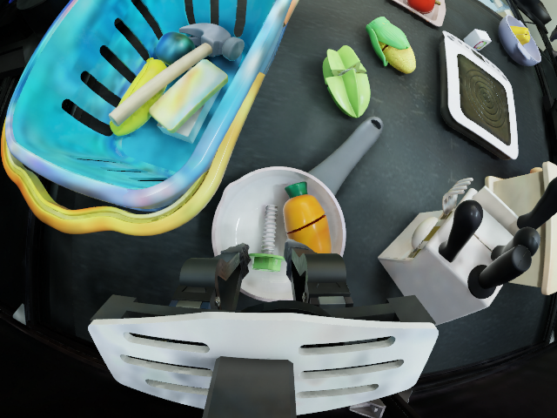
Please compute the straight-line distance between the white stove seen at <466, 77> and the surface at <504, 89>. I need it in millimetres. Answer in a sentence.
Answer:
Measured in 3D, the distance from the white stove seen at <466, 77> to the surface at <504, 89> is 98 millimetres.
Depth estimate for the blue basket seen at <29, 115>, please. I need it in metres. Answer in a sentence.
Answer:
In camera coordinates, the blue basket seen at <29, 115> has a depth of 0.124 metres.
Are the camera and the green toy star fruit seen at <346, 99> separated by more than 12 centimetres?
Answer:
yes
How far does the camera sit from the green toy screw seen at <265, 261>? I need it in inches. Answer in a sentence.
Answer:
The green toy screw seen at <265, 261> is at a depth of 8.4 inches.
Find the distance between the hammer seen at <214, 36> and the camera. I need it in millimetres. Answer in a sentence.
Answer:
The hammer seen at <214, 36> appears at a camera distance of 226 millimetres.
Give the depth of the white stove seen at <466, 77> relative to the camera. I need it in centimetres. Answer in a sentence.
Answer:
Along the camera's viewing axis, the white stove seen at <466, 77> is 25.6 centimetres out.
